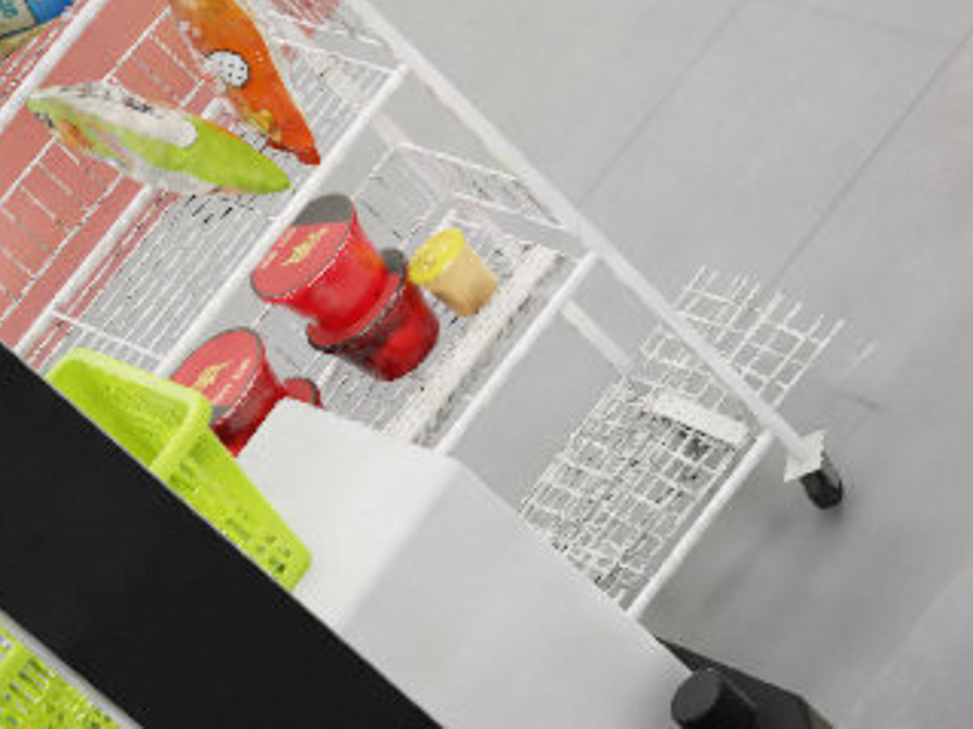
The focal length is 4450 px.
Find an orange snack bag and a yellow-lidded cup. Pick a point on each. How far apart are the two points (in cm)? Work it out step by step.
Orange snack bag: pixel (266, 99), depth: about 389.5 cm
Yellow-lidded cup: pixel (465, 282), depth: about 407.3 cm
Gap in the image plane: about 25.1 cm
Depth gap = 407.3 - 389.5 = 17.8 cm
Straight-line distance = sqrt(gap in the image plane^2 + depth gap^2) = sqrt(25.1^2 + 17.8^2) = 30.8 cm
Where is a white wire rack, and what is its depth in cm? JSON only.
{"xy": [825, 486], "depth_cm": 414.7}
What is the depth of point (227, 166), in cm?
390.2
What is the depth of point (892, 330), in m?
4.291
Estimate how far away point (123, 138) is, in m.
3.849
